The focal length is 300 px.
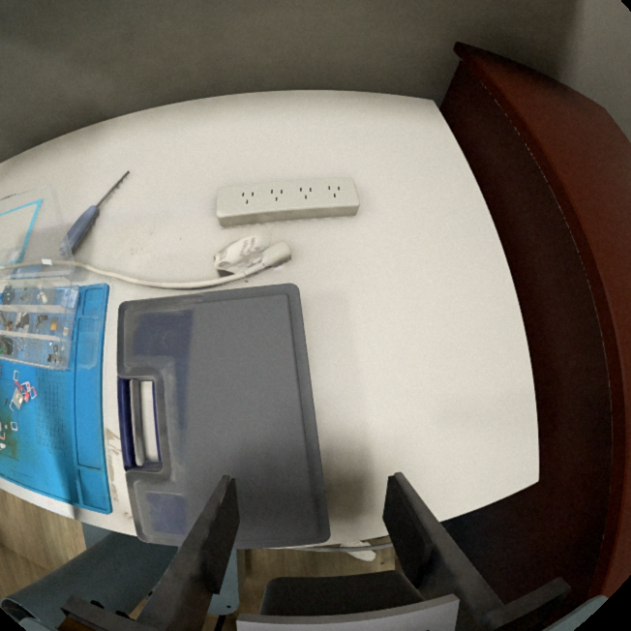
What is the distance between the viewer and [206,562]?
71 millimetres

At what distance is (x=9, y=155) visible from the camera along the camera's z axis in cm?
38.4

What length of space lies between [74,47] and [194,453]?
2.170 ft

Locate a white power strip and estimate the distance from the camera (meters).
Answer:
(278, 198), 0.342 meters

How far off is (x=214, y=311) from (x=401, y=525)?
9.08 inches

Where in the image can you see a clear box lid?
[11, 222]

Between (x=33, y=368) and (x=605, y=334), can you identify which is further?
(x=33, y=368)

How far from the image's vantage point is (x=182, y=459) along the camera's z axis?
23.0cm

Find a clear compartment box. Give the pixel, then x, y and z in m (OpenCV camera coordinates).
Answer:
(50,302), at (-0.350, -0.010, 0.287)

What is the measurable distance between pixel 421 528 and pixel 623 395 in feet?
0.992

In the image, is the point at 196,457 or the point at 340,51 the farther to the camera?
the point at 340,51

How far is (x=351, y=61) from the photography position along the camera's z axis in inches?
15.90

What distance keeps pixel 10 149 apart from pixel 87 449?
2.455 feet

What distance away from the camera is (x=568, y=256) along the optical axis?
0.278 metres

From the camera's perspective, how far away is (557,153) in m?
0.265

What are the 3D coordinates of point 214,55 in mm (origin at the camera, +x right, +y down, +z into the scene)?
(-171, -449, 358)

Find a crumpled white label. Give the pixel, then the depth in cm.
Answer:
(248,257), 34.5 cm

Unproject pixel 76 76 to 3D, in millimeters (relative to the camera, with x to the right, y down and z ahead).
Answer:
(-446, -440, 298)

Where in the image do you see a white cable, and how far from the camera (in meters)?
(271, 254), 0.329 meters

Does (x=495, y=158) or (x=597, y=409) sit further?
(x=495, y=158)

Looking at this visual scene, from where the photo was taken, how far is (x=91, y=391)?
0.938 ft

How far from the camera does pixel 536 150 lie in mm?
275

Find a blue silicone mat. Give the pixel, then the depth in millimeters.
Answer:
(45, 438), 260 millimeters
